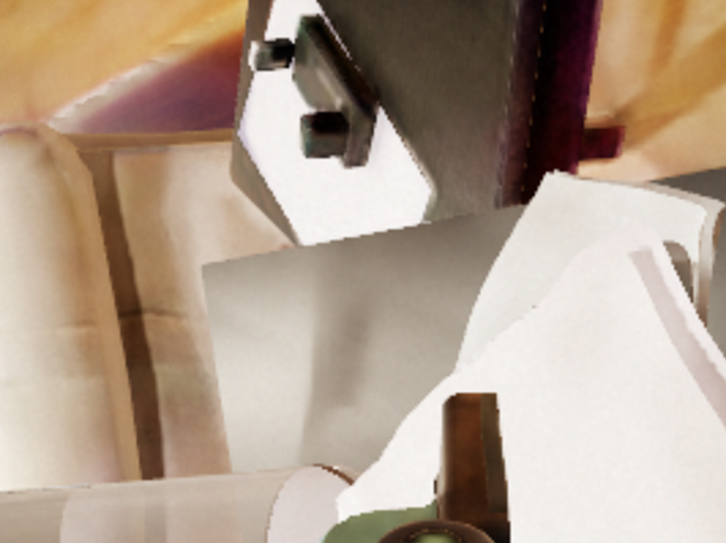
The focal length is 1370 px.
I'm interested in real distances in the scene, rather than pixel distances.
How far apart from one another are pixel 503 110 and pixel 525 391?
2.462ft

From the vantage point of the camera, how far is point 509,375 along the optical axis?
21.9 cm

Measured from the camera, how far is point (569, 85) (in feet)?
3.22

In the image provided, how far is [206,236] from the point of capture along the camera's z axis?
76.78 inches

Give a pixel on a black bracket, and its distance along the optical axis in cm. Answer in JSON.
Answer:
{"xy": [326, 91], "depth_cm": 114.7}

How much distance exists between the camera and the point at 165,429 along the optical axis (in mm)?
1910

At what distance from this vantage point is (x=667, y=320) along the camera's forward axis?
193mm

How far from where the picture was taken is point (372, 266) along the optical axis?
47.0 centimetres

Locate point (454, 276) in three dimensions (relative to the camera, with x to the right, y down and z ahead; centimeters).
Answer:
(2.8, 0.2, 42.0)

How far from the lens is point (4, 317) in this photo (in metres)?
1.82

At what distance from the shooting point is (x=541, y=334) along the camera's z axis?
209 mm

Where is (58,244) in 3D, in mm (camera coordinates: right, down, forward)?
(-387, -33, 1828)
